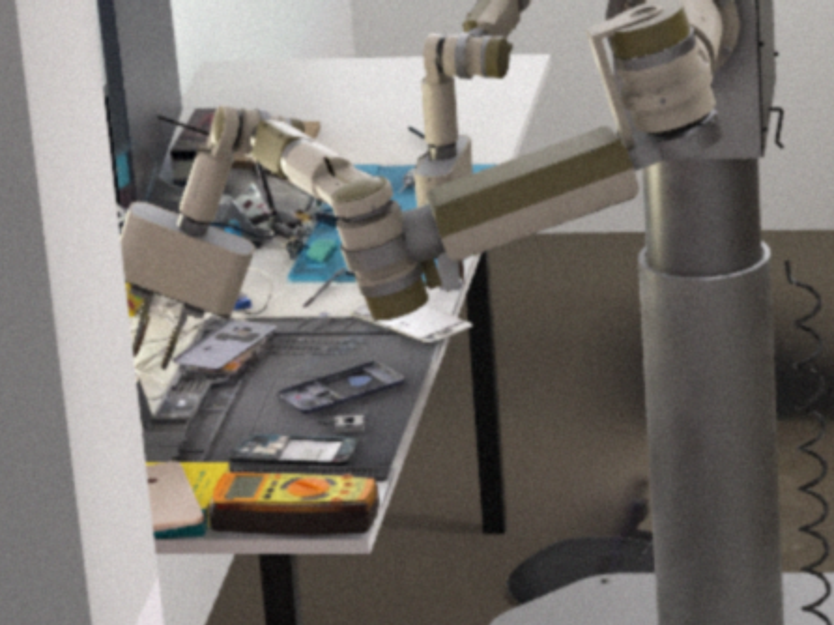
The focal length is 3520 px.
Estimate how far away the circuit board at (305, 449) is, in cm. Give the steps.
Real span ≈ 14.4 cm
Opposite edges: (234, 447), (355, 451)
Apparent span = sqrt((355 - 234)^2 + (451 - 447)^2) = 121 px
Depth = focal length * real span / apparent span = 3520 * 14.4 / 121 = 418.9 cm
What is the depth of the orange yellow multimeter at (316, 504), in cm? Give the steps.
Real span ≈ 18.7 cm
Opposite edges: (209, 504), (379, 504)
Apparent span = 379 - 209 = 170 px
Depth = focal length * real span / apparent span = 3520 * 18.7 / 170 = 387.2 cm
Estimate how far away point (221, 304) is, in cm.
408.7
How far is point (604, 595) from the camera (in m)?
4.645
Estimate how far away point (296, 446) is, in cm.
410.1
